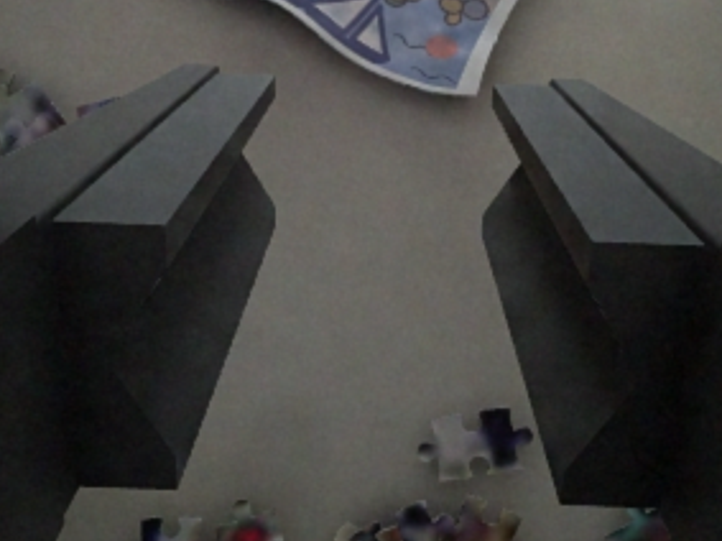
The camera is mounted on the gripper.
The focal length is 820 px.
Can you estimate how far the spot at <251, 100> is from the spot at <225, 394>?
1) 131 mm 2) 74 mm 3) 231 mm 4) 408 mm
1

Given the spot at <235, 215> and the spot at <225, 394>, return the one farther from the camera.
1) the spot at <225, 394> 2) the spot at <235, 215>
1

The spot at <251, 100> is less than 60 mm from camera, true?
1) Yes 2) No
2

